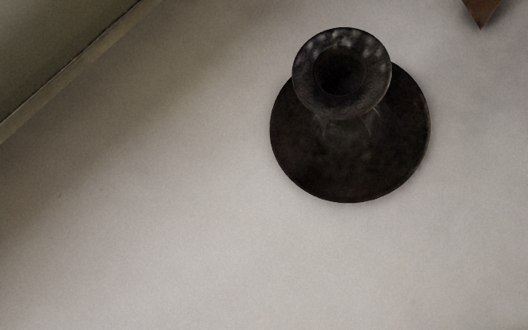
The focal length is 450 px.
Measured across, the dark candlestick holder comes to 9.5 cm.
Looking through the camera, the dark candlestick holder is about 23.7 cm away.
